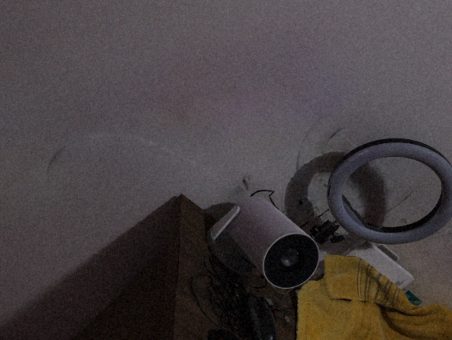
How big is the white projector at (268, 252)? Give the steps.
True span ≈ 19.0 cm
Opposite edges: (224, 215), (304, 282)
Span in the image = √((304 − 224)² + (282 − 215)²) = 104 px
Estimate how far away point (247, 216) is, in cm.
83.0
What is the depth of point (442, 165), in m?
0.775
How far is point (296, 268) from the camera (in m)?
0.755
